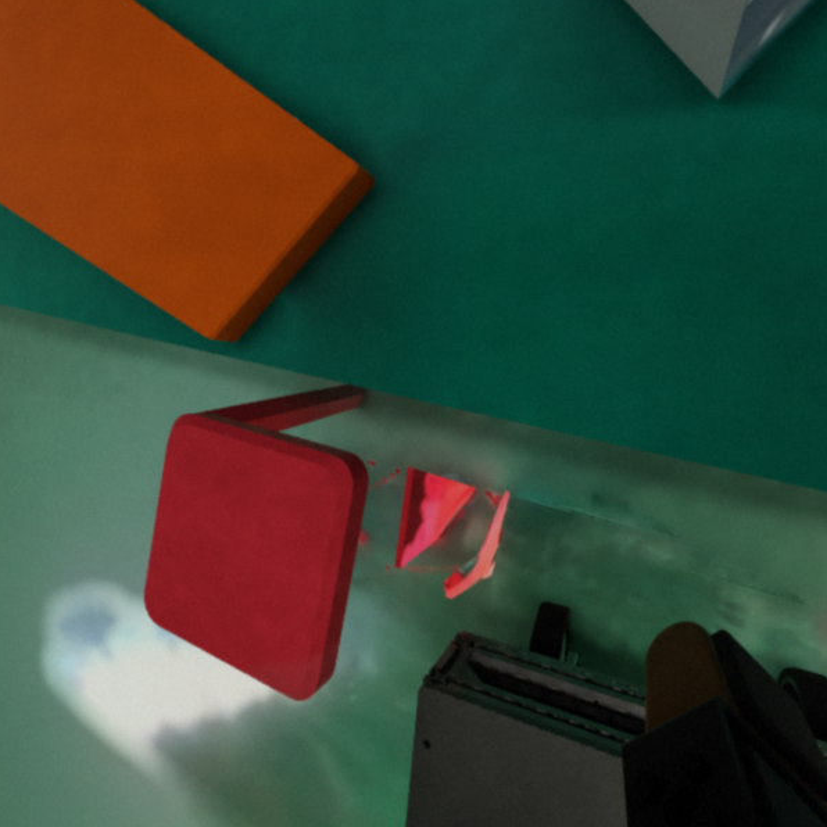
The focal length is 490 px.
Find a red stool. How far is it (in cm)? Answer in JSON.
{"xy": [256, 490], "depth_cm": 51.4}
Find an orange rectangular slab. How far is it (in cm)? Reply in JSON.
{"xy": [135, 143], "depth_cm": 21.0}
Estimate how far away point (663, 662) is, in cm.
10.4
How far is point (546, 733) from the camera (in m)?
0.479
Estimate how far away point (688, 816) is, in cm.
7.2
